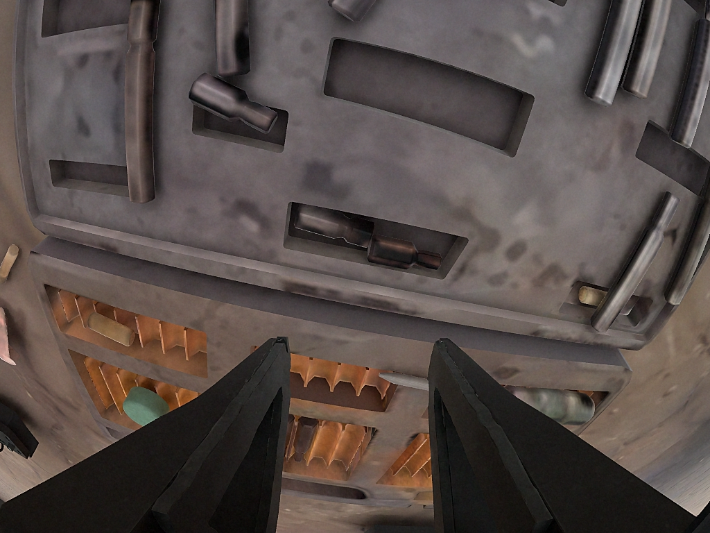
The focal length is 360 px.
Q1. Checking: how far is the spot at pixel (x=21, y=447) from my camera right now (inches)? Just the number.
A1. 10.0

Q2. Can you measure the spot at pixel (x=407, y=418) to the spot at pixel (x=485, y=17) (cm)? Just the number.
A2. 17.5

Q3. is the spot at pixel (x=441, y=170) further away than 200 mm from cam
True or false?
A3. false

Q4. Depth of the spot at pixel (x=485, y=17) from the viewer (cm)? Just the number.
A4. 8.6

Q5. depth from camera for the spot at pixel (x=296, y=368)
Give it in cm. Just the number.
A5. 17.3

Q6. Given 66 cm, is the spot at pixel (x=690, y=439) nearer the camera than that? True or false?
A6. true

